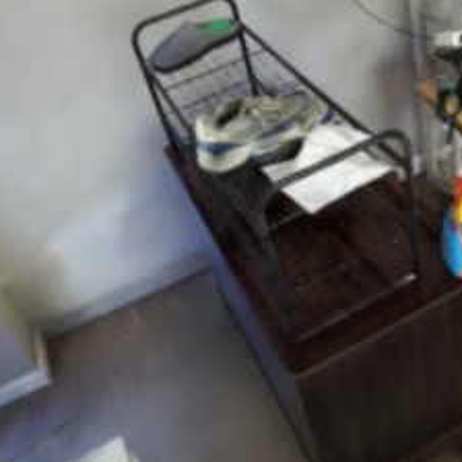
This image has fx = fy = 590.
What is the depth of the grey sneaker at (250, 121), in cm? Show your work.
Physical span ≈ 11.0 cm
Edge pixels: (238, 97), (264, 148)
Span in the image = √((264 - 238)² + (148 - 97)²) = 57 px
Depth = focal length · physical span / span in the image = 590 · 11.0 / 57 = 113.9 cm
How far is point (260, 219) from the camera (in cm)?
93.9
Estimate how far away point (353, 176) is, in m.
1.018
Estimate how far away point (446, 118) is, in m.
1.097
